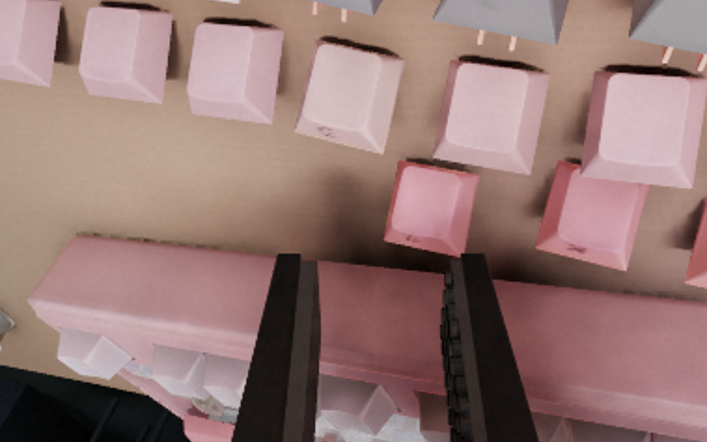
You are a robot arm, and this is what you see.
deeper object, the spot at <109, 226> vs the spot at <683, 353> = spot at <109, 226>
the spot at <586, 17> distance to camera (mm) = 122
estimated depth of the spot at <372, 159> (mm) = 171
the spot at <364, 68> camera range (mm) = 138
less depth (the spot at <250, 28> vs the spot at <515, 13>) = spot at <515, 13>
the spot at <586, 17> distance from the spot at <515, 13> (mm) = 23
